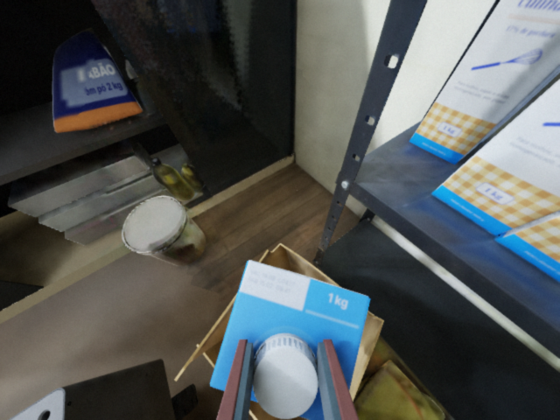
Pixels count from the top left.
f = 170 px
Range to the white pail located at (170,234)? Answer in a sentence.
That's 532 millimetres.
Estimate depth: the point at (454,74). Tell me briefly.
Estimated at 210 millimetres.
How far apart are the white pail located at (170,234) and the point at (253,403) in real space, point to point? Tell me briefly.
457 millimetres
distance from the point at (454,74) to the point at (489,224)? Answer in a sentence.
I get 184 millimetres.
Which object, the point at (253,403) or the point at (35,373), has more distance to the camera? Answer in a sentence.
The point at (35,373) is farther.
Report the depth value at the point at (554,336). Answer in a sentence.
It's about 155 millimetres away.
From this vantage point, how far off is the point at (489,224)? Answer in a sentence.
It's 197 millimetres away.
